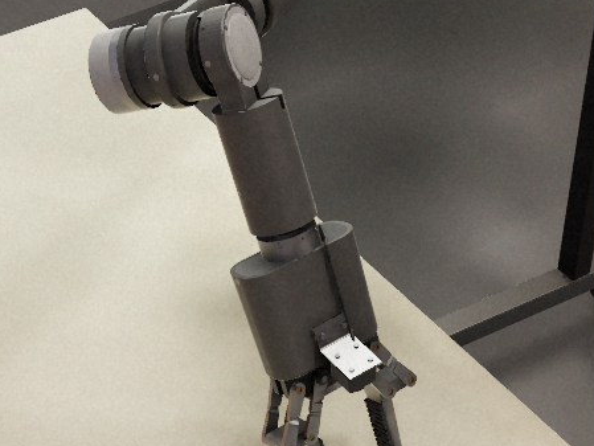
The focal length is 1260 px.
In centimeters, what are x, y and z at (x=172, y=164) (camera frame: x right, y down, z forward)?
(-12.2, -5.7, 124.6)

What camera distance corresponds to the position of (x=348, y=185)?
244.0 centimetres

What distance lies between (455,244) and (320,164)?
0.35 m

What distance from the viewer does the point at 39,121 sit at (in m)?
1.31

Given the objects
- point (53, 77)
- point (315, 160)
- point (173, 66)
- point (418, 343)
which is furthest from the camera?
point (315, 160)

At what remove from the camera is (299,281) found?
0.84m

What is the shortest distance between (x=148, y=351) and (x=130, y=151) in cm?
28.0

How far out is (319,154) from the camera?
8.266 ft

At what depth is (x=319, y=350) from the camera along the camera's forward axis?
2.818ft

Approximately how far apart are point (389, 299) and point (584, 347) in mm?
1089

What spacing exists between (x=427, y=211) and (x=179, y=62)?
5.282ft

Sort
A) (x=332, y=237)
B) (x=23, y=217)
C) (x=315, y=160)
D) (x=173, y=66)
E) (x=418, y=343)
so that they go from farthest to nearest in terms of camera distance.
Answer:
(x=315, y=160) → (x=23, y=217) → (x=418, y=343) → (x=332, y=237) → (x=173, y=66)

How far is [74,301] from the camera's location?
1102 mm

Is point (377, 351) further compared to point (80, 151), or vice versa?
point (80, 151)

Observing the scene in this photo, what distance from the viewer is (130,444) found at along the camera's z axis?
3.207 feet

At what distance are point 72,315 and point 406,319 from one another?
288mm

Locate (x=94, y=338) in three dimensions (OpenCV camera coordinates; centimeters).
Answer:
(-17.1, 9.8, 106.7)

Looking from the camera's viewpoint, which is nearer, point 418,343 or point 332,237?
point 332,237

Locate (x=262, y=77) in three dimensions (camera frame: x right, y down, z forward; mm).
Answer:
(-23, -95, 833)

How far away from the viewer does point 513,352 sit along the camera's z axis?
2090 millimetres

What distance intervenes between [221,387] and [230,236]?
0.612ft

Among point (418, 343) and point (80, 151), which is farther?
point (80, 151)

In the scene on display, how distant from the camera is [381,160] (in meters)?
2.50
